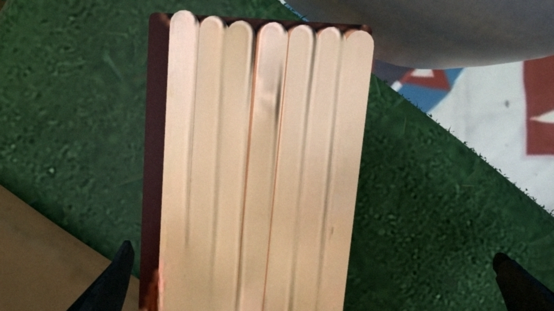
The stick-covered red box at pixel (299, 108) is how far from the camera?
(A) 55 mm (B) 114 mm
(B)
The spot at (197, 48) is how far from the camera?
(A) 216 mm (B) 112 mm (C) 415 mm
(B)
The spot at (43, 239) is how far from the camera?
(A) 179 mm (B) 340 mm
(A)
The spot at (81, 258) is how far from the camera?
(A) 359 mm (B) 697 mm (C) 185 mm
(C)
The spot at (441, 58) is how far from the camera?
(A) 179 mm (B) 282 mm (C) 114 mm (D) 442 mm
(B)
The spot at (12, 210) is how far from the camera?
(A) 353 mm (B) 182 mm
(B)
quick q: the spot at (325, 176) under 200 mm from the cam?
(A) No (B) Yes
(B)
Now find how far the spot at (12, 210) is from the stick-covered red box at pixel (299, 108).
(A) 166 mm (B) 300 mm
(A)
